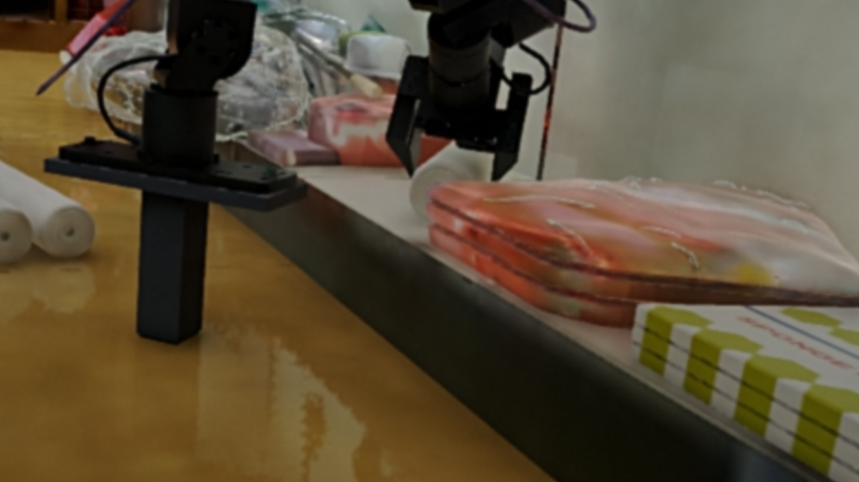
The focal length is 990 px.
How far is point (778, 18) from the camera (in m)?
0.93
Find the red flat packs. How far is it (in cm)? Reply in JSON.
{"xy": [792, 244], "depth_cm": 72.9}
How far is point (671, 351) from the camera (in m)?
0.60
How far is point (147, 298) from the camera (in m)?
0.86
